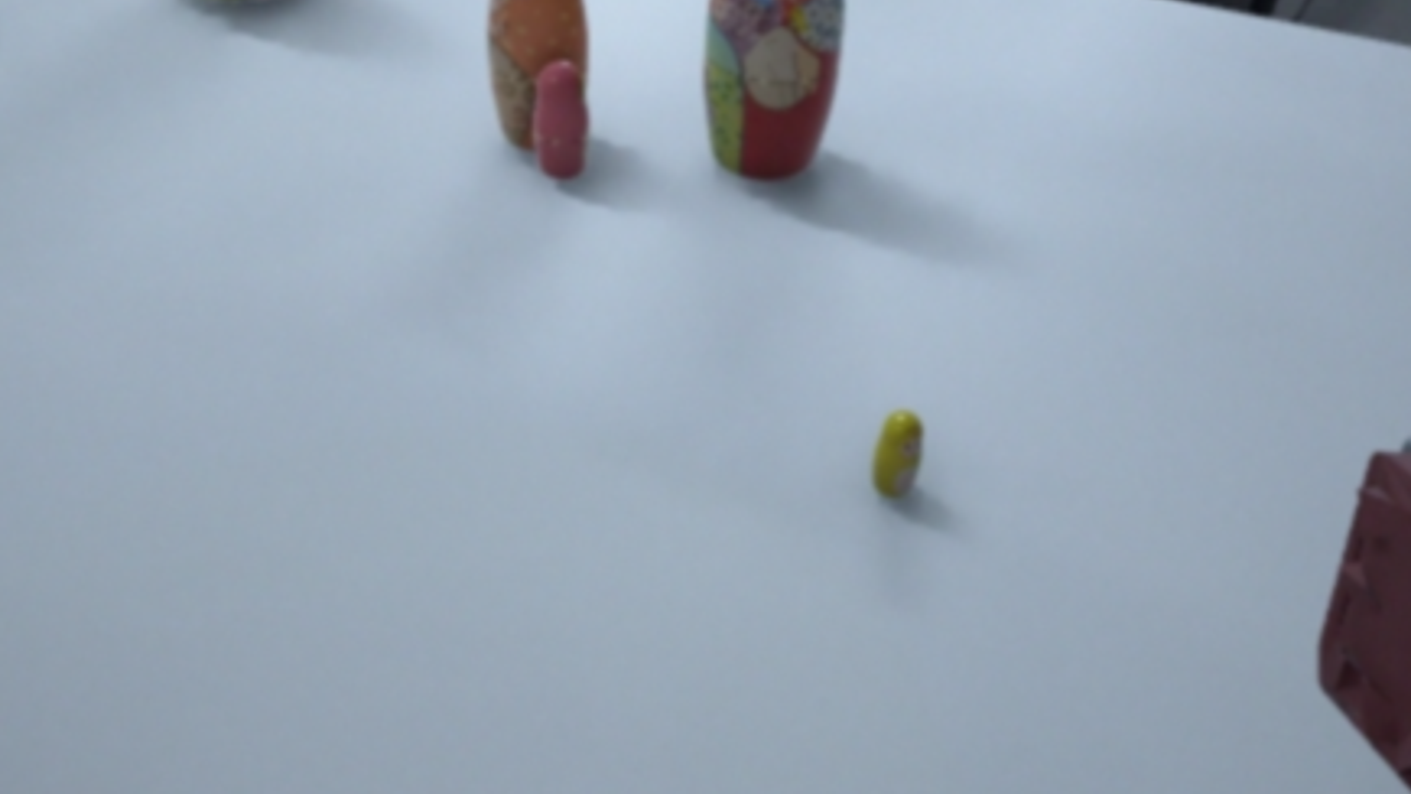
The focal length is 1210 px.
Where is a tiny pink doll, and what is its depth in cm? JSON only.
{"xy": [557, 109], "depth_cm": 47.9}
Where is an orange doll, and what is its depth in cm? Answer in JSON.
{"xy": [557, 27], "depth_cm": 48.2}
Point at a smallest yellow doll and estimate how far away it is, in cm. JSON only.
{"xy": [895, 453], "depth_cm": 34.8}
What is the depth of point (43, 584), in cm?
31.7
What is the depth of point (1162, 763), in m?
0.292
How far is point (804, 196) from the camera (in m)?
0.500
